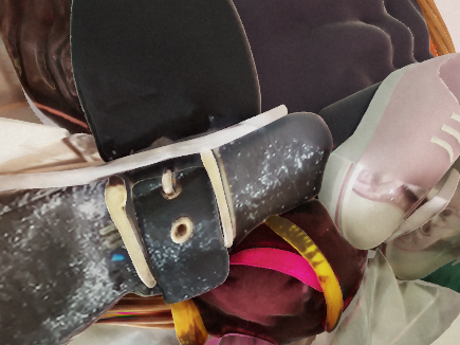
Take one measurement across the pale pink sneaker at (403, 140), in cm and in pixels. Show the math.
Physical size: about 6.1 cm
Endpoints: (366, 111), (445, 172)
Apparent size = sqrt((445 - 366)^2 + (172 - 111)^2) = 100 px
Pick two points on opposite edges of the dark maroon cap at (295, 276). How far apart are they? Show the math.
Physical size: about 7.4 cm
Endpoints: (239, 333), (340, 232)
Apparent size = sqrt((340 - 239)^2 + (333 - 232)^2) = 143 px
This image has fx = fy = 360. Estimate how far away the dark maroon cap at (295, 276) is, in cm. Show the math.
Depth = focal length * physical size / apparent size = 360 * 7.4 / 143 = 18.6 cm
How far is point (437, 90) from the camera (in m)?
0.199
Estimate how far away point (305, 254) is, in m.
0.181
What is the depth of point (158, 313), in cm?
17.4
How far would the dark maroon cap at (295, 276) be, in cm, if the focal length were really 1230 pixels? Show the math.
Depth = focal length * physical size / apparent size = 1230 * 7.4 / 143 = 63.7 cm
